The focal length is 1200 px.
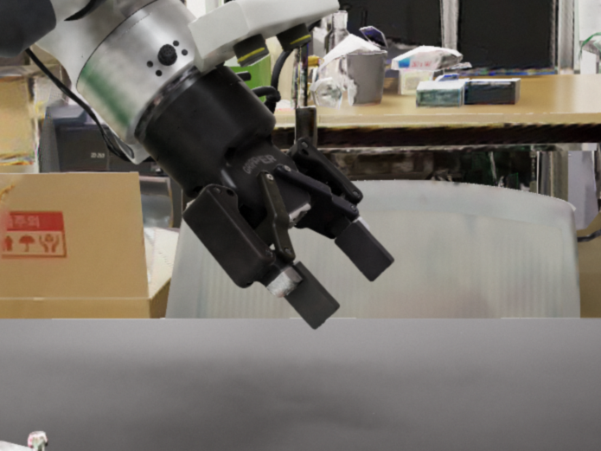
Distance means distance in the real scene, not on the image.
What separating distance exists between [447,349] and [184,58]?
422 millimetres

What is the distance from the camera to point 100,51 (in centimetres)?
72.3

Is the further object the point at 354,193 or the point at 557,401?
the point at 557,401

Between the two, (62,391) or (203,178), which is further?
(62,391)

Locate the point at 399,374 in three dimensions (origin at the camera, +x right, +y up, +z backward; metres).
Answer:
(0.080, -0.120, -0.972)

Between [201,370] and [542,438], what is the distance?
0.297m

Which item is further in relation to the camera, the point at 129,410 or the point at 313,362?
the point at 313,362

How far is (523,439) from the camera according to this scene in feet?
2.736

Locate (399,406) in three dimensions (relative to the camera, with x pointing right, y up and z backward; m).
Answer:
(0.074, -0.136, -0.901)

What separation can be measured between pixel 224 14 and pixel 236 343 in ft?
1.495

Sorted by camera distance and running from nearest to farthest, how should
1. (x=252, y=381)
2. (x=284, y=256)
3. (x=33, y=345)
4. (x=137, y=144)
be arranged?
(x=284, y=256) → (x=137, y=144) → (x=252, y=381) → (x=33, y=345)

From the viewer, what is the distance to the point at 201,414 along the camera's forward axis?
89.5 cm

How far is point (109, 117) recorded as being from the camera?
29.21 inches

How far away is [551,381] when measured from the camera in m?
0.948

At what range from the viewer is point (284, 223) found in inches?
27.99

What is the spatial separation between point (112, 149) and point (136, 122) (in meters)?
0.111

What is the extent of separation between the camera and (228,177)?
2.350 feet

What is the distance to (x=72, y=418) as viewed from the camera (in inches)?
35.12

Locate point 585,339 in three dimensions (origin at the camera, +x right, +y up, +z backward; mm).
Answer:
(248, -99, -1050)

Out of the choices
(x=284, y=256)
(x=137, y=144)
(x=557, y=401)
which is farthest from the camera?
(x=557, y=401)

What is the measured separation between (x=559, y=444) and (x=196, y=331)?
0.392m

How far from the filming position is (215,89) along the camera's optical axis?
727 millimetres

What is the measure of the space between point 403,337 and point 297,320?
111mm
